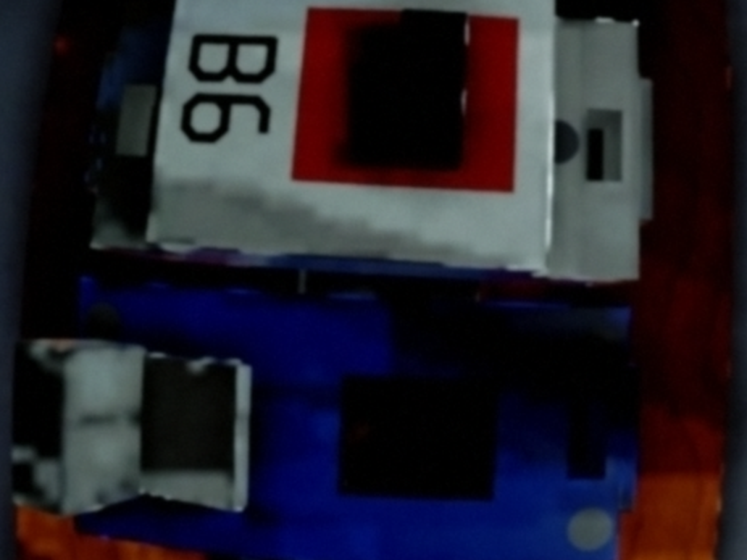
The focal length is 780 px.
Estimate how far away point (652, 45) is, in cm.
13.1
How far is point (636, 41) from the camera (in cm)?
10.5
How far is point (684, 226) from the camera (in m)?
0.126
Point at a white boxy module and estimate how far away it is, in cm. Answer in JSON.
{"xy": [291, 76], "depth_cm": 8.5}
